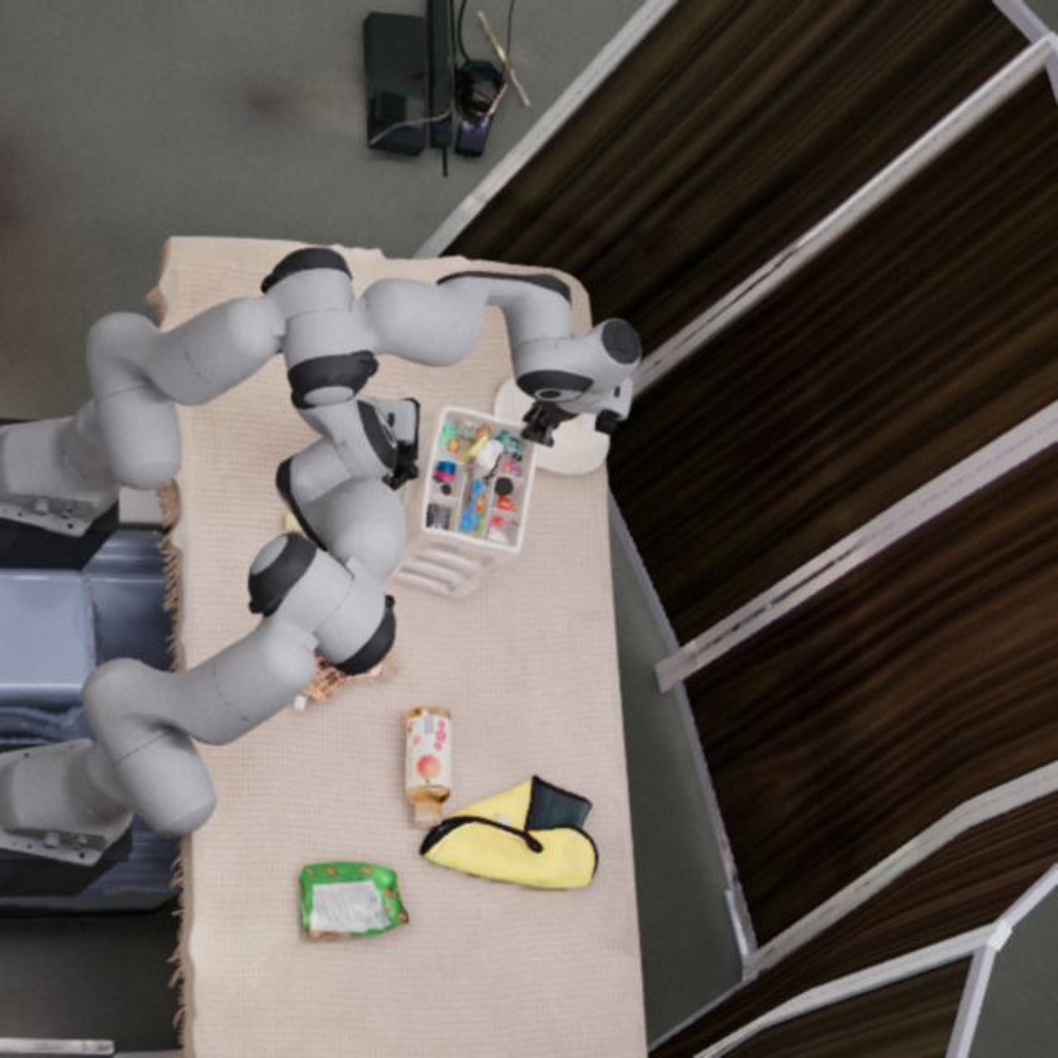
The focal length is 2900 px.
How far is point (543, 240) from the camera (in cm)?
514.0
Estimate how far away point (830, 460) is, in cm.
471.7
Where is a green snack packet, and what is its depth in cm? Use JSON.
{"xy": [334, 898], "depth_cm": 429.5}
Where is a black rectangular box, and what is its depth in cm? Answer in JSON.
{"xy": [392, 90], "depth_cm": 561.9}
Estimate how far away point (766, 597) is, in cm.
500.7
